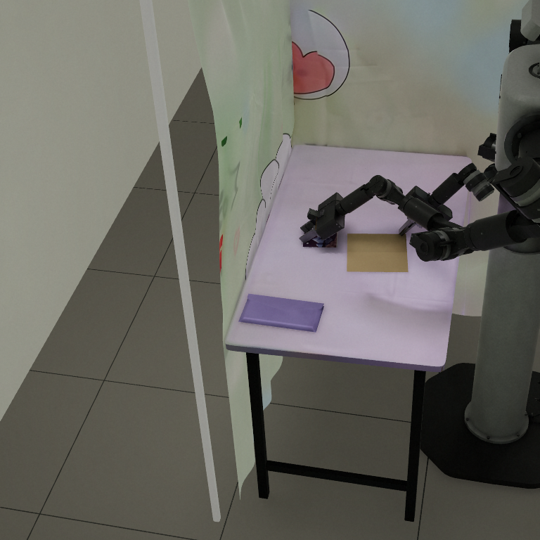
- From the spot at <342, 215>, how far is the spot at <50, 515> in m? Round it. Leave out the unit.
= 1.3
- Of the two, the tan rectangular paper seen at <389, 252> and the spot at <497, 176>, which one is farther back?
= tan rectangular paper seen at <389, 252>
- Distance from the flat purple rectangle seen at <279, 311> to the spot at <521, 302> in m? Round it. Leave out the unit.
= 0.7
- Distance of the flat purple rectangle seen at <279, 311> from camera < 1 m? Reply YES or NO.
= NO
- Find the distance between the spot at <522, 384> and the tan rectangular paper seen at <389, 252>. Use m. Round it. Leave out the unit.
= 0.6
